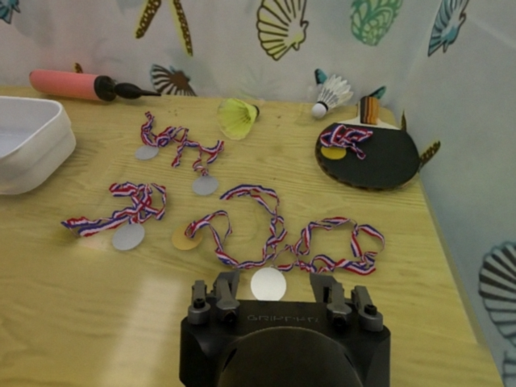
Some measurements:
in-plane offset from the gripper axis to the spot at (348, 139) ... right: 4.9in, then up: 6.4in
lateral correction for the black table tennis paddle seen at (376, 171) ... right
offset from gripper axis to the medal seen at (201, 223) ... left: 3.3in, then up: 1.5in
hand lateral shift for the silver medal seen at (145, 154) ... left: 8.3in
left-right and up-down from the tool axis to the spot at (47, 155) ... left: 13.1in, then up: 5.2in
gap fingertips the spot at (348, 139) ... 10.3in
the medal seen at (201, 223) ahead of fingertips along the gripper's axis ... 2.5in
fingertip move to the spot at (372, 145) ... right: 6.6in, then up: 6.1in, then forward: 6.8in
